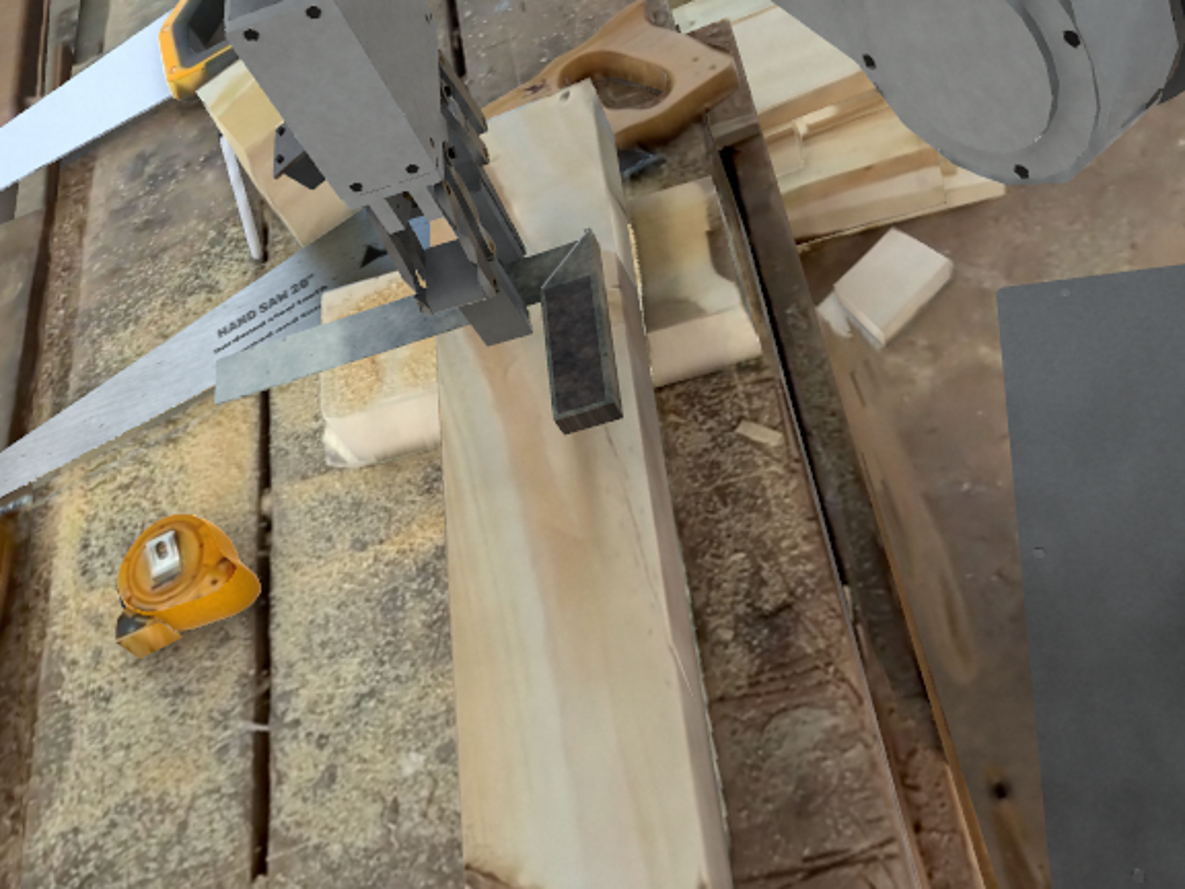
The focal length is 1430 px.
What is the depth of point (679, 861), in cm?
54.7
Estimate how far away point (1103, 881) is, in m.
1.04
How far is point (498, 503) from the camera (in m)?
0.66
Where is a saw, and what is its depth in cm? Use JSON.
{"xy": [163, 54], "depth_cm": 107.1}
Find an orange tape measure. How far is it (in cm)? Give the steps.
Pixel: (190, 556)
Edge pixels: (121, 602), (235, 549)
Span in the image = √((235 - 121)² + (602 - 549)²) = 126 px
Real span ≈ 6.9 cm
Depth = focal length · real span / span in the image = 1430 · 6.9 / 126 = 78.3 cm
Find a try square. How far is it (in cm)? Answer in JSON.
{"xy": [560, 280], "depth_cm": 64.2}
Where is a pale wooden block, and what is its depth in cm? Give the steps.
Pixel: (686, 317)
Edge pixels: (659, 191), (708, 372)
Span in the image = √((708 - 659)² + (372 - 191)²) = 188 px
Real span ≈ 10.6 cm
Depth = focal length · real span / span in the image = 1430 · 10.6 / 188 = 80.6 cm
